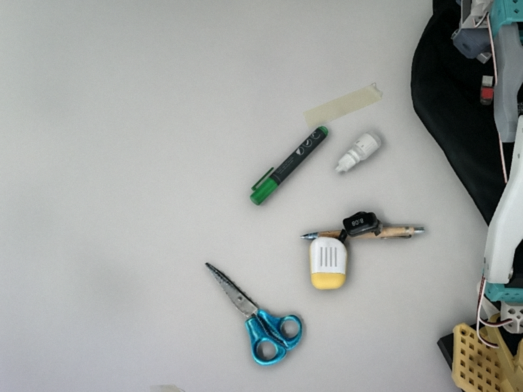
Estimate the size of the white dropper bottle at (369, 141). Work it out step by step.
True size ≈ 3.2 cm
Edge pixels: (356, 153), (377, 135)
Apparent size = √((377 − 356)² + (153 − 135)²) = 28 px
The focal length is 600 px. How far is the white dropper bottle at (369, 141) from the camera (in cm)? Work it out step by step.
Distance = focal length × true size ÷ apparent size = 600 × 3.2 ÷ 28 = 68.6 cm
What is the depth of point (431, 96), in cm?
68.7
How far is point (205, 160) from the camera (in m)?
0.725
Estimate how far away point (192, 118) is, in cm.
75.6
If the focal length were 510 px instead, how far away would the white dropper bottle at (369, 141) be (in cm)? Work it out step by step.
Distance = focal length × true size ÷ apparent size = 510 × 3.2 ÷ 28 = 58.3 cm
